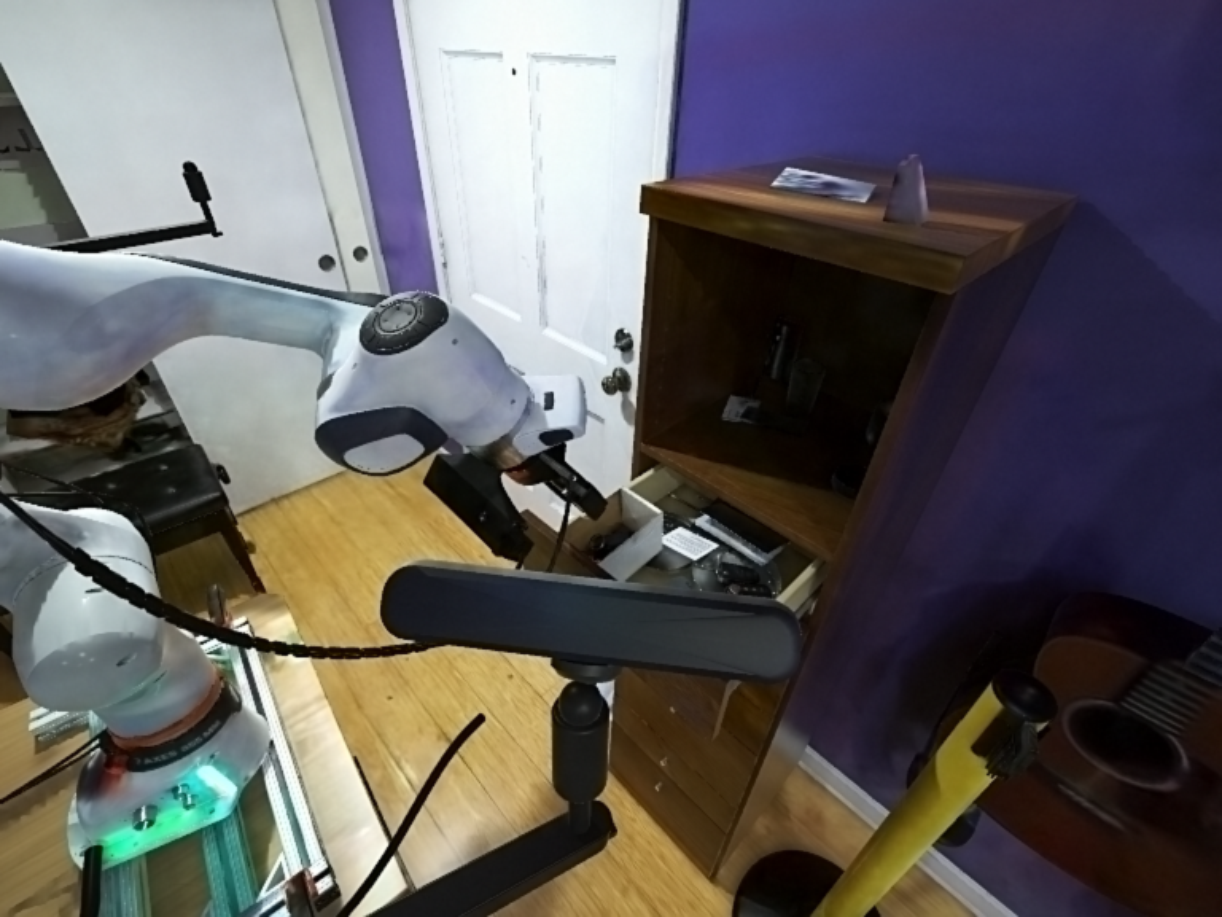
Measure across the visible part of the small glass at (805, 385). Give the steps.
Real size ~ 9.6 cm
Endpoints: (800, 415), (810, 360)
Size in pixels = sqrt((810 - 800)**2 + (415 - 360)**2) = 56 px
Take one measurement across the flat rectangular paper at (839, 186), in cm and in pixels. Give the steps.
Real size ~ 11.2 cm
Endpoints: (778, 178), (874, 192)
Size in pixels = sqrt((874 - 778)**2 + (192 - 178)**2) = 97 px
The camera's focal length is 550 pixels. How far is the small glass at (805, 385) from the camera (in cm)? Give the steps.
Distance from the camera = focal length * real size / size in pixels = 550 * 9.6 / 56 = 94.3 cm
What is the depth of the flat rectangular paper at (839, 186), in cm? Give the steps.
Distance from the camera = focal length * real size / size in pixels = 550 * 11.2 / 97 = 63.5 cm
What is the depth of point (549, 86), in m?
1.272
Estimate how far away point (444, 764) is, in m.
0.191
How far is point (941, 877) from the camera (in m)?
1.349
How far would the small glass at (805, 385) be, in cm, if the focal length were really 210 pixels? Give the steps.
Distance from the camera = focal length * real size / size in pixels = 210 * 9.6 / 56 = 36.0 cm
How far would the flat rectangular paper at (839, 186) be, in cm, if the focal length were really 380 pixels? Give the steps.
Distance from the camera = focal length * real size / size in pixels = 380 * 11.2 / 97 = 43.9 cm
